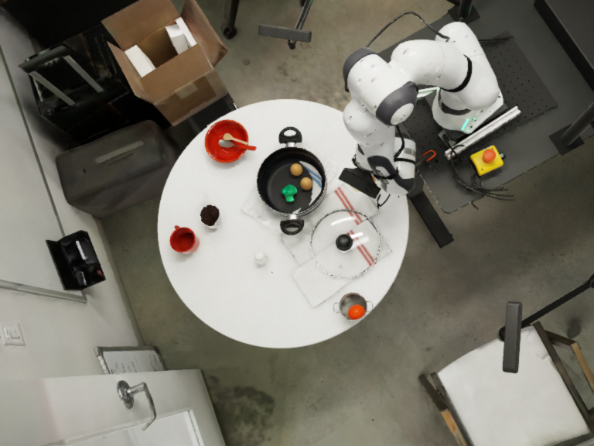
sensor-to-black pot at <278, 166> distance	2.46 m
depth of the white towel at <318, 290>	2.36 m
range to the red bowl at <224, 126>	2.49 m
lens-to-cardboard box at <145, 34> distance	2.58 m
